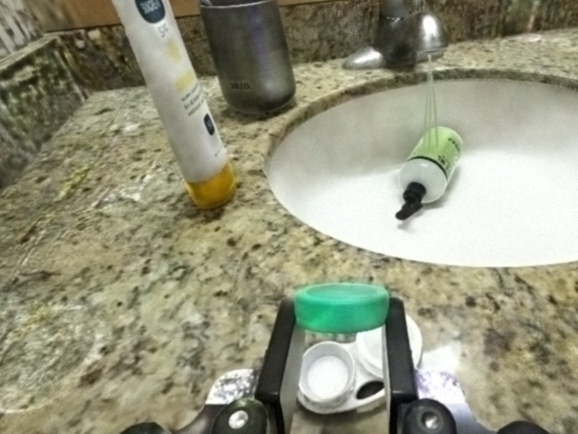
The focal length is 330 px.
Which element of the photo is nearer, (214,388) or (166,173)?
(214,388)

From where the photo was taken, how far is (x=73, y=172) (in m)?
0.364

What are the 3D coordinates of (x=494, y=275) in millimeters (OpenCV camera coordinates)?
(125, 35, 177)

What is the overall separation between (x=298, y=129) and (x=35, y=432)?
1.158ft

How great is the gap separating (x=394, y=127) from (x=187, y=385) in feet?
1.538

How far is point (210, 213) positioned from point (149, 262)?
5.5cm

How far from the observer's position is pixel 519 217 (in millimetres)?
366

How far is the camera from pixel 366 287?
0.366 ft

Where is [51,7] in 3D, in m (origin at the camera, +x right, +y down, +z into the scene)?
(-0.277, -0.258, 0.473)

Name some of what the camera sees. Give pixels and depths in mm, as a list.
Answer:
- gray metal cup [253, 77]: 363 mm
- faucet [394, 7]: 417 mm
- white tube [172, 87]: 222 mm

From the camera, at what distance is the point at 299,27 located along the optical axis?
491 millimetres

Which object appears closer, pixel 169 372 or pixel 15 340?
pixel 169 372

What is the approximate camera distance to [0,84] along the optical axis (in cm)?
38.0

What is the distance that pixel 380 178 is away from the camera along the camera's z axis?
1.660 ft

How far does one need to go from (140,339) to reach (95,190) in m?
0.178

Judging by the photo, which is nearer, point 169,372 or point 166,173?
point 169,372

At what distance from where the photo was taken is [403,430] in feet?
0.223

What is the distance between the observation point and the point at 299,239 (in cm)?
23.4
